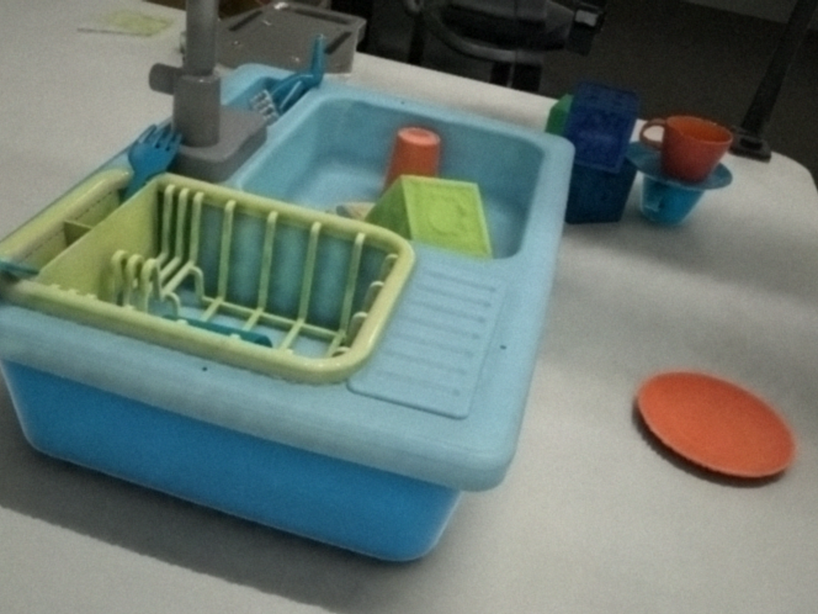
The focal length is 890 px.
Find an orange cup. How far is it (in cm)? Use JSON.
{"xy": [678, 148], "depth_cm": 75.7}
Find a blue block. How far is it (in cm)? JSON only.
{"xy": [606, 131], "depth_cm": 72.0}
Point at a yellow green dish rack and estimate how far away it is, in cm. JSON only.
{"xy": [86, 233], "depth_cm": 43.3}
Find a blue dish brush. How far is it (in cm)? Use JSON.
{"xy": [292, 91], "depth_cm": 65.4}
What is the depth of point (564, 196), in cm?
57.7
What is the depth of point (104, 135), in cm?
76.9
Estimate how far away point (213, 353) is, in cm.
37.7
